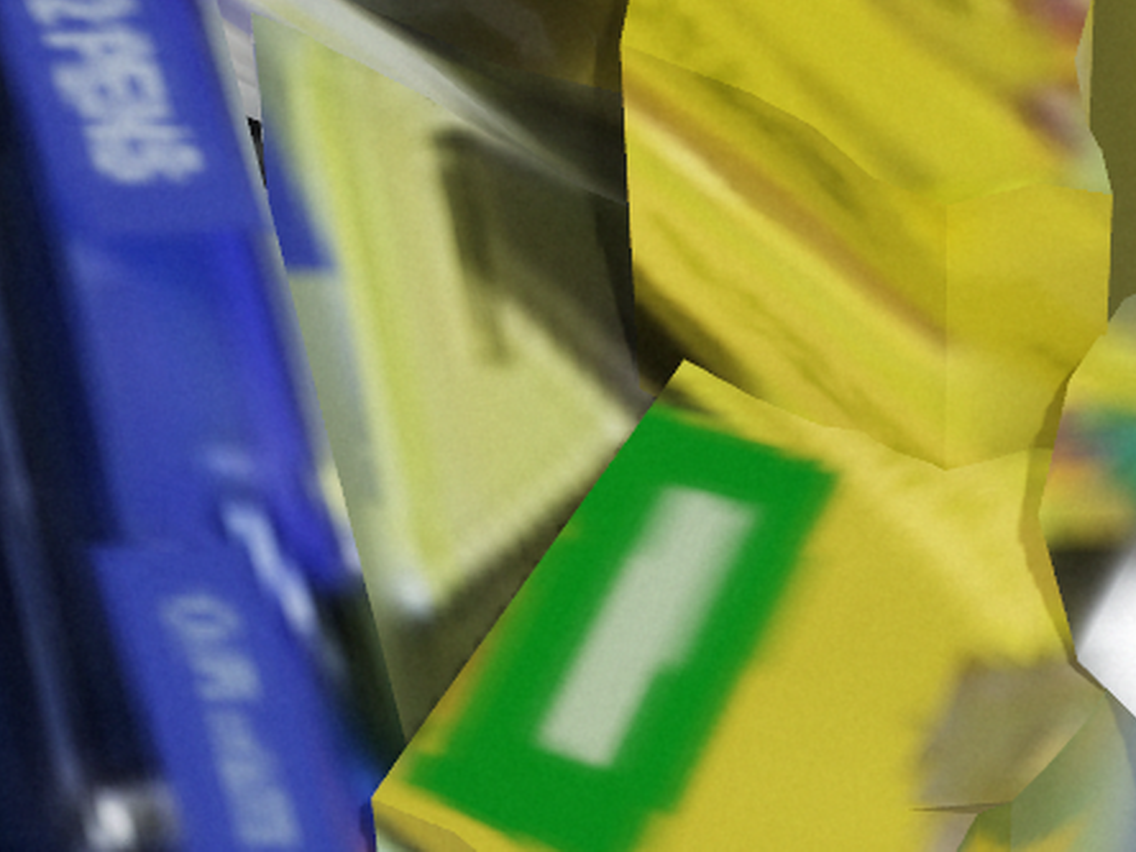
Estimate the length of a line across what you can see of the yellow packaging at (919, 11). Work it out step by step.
Real size ~ 5.4 cm
Endpoints: (624, 27), (1092, 2)
Size in pixels = sqrt((1092 - 624)**2 + (27 - 2)**2) = 469 px
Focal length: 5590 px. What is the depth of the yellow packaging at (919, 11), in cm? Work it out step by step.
Distance = focal length * real size / size in pixels = 5590 * 5.4 / 469 = 64.4 cm
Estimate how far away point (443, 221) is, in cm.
68.4
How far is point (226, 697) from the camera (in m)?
0.642
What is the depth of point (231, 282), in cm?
67.2
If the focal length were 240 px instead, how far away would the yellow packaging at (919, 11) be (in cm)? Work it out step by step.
Distance = focal length * real size / size in pixels = 240 * 5.4 / 469 = 2.8 cm
